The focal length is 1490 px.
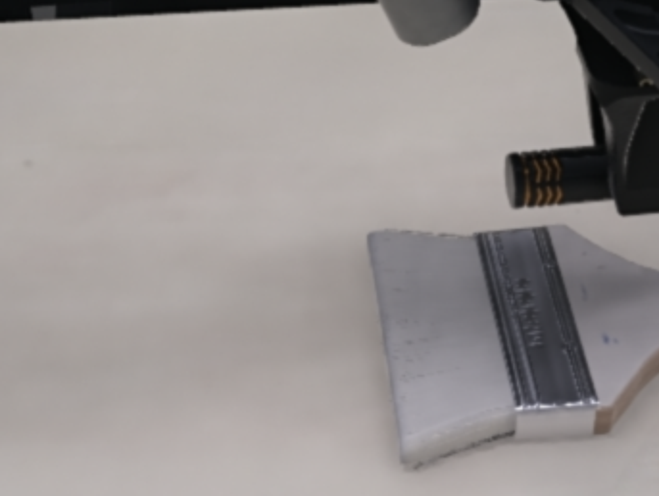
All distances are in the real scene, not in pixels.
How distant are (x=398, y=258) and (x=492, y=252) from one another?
3.5 centimetres

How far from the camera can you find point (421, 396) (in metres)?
0.518

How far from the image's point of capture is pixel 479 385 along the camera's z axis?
52.0 cm

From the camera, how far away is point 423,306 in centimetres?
54.8

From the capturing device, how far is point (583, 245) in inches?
22.38

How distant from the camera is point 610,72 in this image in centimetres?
43.6

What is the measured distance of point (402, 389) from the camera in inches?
20.52

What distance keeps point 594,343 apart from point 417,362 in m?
0.063

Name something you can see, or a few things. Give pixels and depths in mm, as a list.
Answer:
- paintbrush (458, 316): 544 mm
- black screwdriver (575, 172): 492 mm

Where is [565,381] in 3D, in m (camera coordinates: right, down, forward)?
(0.081, 0.046, 0.520)

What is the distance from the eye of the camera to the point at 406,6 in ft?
1.284

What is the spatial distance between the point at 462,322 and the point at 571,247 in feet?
0.189

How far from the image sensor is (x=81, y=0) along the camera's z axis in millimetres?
813

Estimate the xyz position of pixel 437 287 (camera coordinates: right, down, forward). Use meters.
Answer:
(0.040, 0.014, 0.555)
